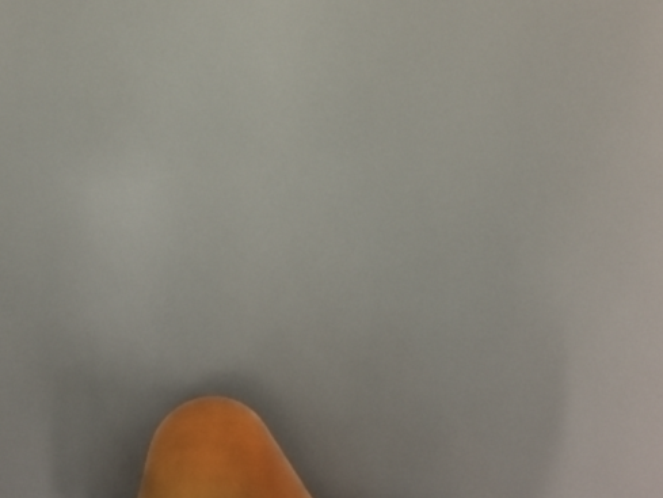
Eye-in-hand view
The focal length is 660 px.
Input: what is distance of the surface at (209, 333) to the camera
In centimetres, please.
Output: 19.4 centimeters
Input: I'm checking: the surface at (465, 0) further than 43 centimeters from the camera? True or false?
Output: false
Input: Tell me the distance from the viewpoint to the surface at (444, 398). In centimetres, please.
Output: 20.6 centimeters
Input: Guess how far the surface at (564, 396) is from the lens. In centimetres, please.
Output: 21.2 centimeters
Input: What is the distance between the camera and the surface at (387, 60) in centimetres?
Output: 19.8 centimeters
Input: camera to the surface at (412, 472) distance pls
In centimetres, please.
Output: 20.6 centimeters
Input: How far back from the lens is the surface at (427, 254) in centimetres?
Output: 20.3 centimeters
